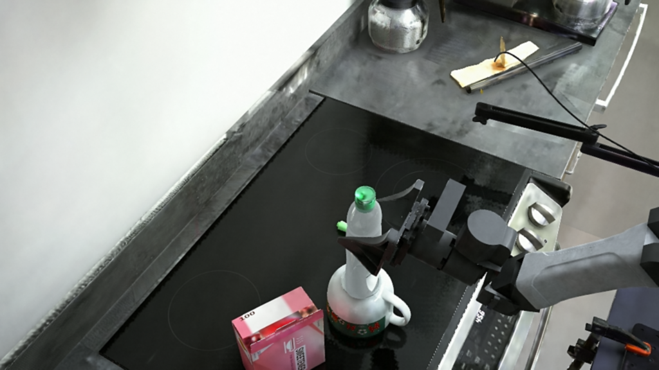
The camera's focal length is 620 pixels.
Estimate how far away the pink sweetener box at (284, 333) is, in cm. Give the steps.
True size ~ 13.8 cm
Opposite edges: (238, 346), (323, 323)
Size in pixels = sqrt((323 - 238)**2 + (346 - 323)**2) = 88 px
Distance from the camera = focal length * true size / size in pixels = 620 * 13.8 / 88 = 97.2 cm
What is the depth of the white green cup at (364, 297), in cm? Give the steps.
True size ~ 12.4 cm
Opposite edges: (326, 310), (393, 289)
Size in pixels = sqrt((393 - 326)**2 + (310 - 289)**2) = 70 px
Distance from the camera = focal length * true size / size in pixels = 620 * 12.4 / 70 = 109.8 cm
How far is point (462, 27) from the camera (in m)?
1.734
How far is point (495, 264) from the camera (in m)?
0.847
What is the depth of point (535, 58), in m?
1.633
